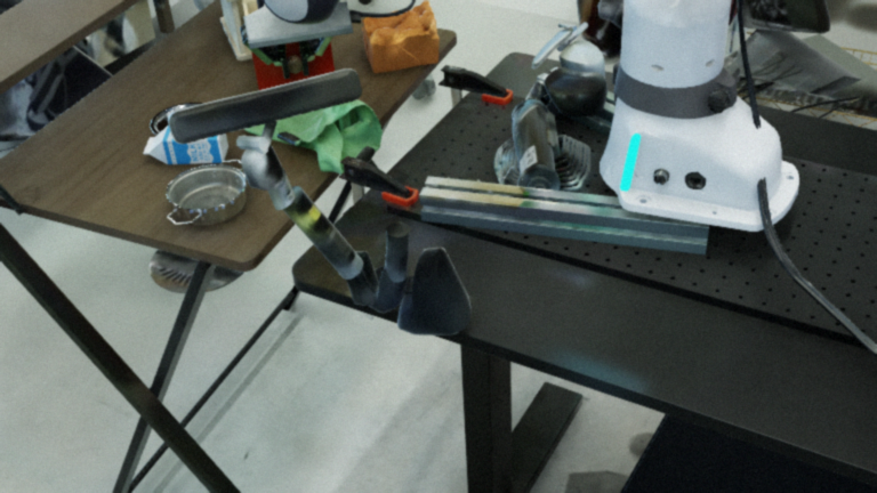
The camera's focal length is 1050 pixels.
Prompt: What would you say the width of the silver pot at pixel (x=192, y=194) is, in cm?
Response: 10

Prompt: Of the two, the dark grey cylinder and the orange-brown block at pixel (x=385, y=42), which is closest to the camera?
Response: dark grey cylinder

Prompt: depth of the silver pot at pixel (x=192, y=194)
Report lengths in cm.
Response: 135

